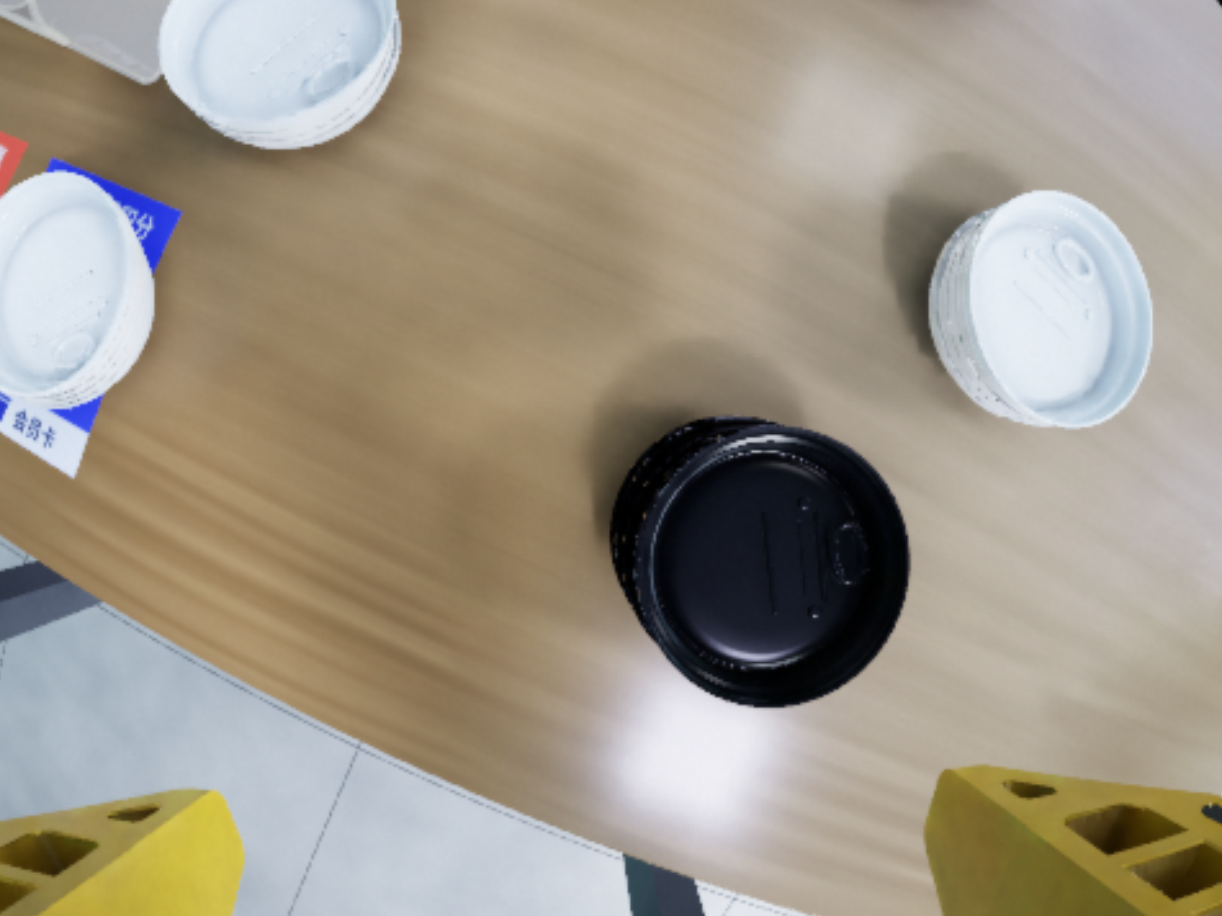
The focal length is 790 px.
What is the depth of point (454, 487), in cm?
28.4
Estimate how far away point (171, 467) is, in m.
0.283
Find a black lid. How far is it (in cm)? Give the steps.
Location: (803, 513)
Endpoints: (774, 427), (774, 706)
Size in pixels = 706 - 427 = 279 px
Physical size ≈ 8.4 cm
Depth = focal length · physical size / size in pixels = 790 · 8.4 / 279 = 23.8 cm
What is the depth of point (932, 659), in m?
0.290
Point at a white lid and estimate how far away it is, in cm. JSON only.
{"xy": [42, 307], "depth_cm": 24.8}
